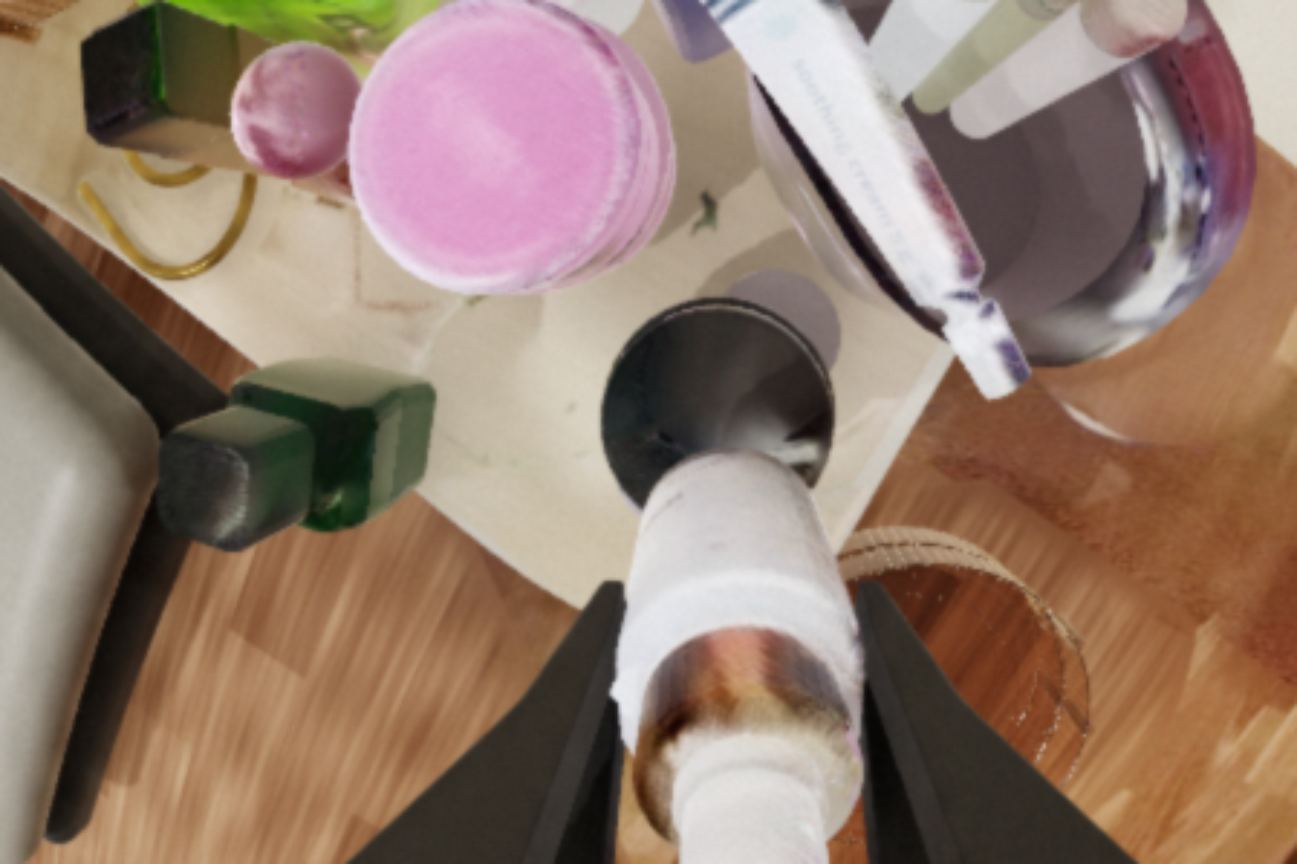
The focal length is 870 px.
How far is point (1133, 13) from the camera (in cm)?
14.0
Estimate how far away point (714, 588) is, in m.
0.12
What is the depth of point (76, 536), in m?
0.40
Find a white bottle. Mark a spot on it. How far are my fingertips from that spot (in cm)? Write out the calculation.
Where the fingertips would meet: at (741, 606), depth ≈ 13.2 cm
White bottle: at (749, 556), depth ≈ 12.6 cm
Forward = object depth − fingertip depth = 12.6 − 13.2 = -0.6 cm
Right of the fingertips ≈ 0.1 cm
Down from the fingertips ≈ -0.9 cm
Straight-line distance = √(forward² + right² + down²) = √((-0.6)² + 0.1² + (-0.9)²) = 1.1 cm
